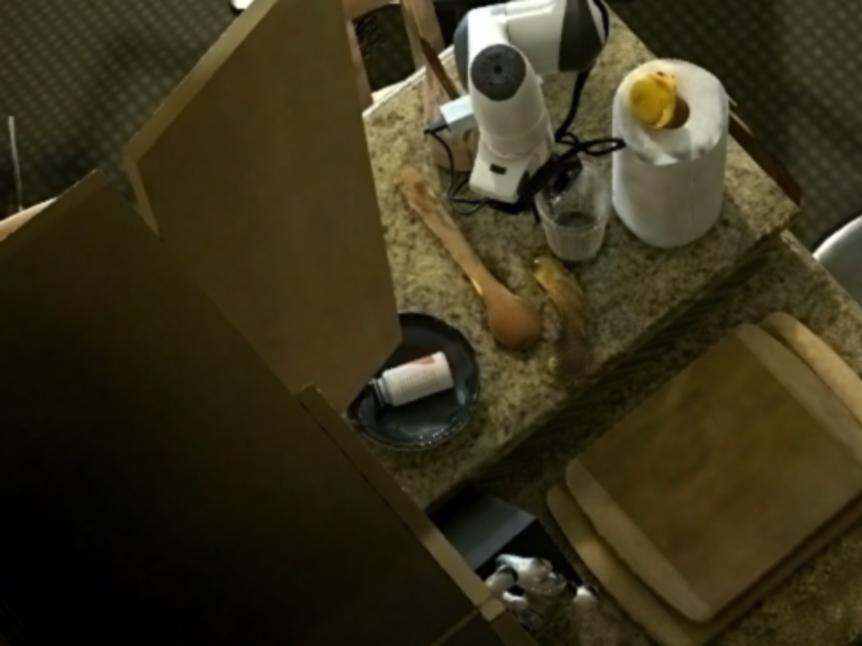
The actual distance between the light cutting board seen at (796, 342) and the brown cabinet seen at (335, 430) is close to 1.80 metres.
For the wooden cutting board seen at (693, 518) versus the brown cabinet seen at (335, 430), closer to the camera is the brown cabinet.
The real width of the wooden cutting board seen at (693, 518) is 0.37 metres.
